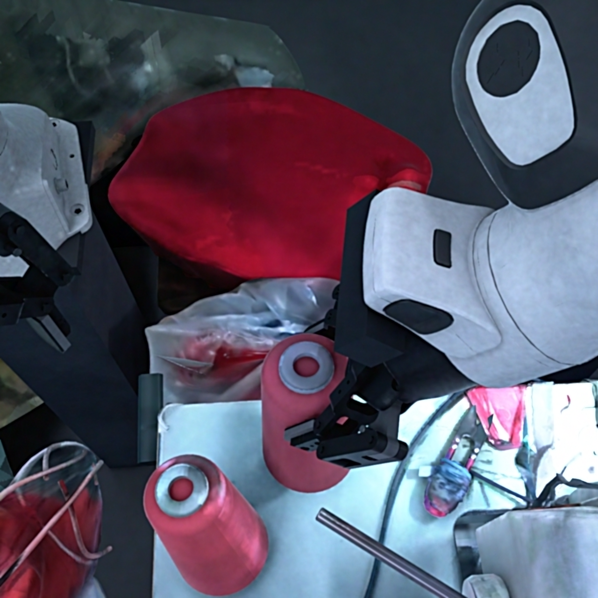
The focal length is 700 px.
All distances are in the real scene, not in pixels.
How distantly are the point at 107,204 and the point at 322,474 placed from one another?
42.02 inches

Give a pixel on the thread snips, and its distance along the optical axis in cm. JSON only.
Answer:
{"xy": [458, 477], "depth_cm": 62.1}

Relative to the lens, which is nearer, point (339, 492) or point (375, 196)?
point (375, 196)

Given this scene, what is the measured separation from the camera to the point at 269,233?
1063mm

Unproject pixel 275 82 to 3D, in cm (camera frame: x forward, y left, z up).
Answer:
(133.3, 4.4, 41.4)

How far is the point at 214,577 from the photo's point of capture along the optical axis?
53.7 centimetres

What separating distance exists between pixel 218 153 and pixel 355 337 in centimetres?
86.5

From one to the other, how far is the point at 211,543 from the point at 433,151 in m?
1.436

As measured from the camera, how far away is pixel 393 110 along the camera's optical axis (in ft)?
5.974

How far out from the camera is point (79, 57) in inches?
46.87

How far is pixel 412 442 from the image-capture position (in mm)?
655

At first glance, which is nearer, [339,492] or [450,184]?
[339,492]

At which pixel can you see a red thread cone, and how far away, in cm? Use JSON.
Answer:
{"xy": [222, 551], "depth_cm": 50.6}

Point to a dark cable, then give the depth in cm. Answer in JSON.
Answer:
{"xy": [410, 449], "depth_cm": 64.8}

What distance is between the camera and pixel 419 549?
2.001 ft

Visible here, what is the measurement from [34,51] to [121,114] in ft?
0.644

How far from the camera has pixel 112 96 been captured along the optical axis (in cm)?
125.1

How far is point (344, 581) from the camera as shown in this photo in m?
0.599

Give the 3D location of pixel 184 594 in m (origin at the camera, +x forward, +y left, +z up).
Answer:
(0.596, 0.098, -0.252)

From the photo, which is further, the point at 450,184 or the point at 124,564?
the point at 450,184
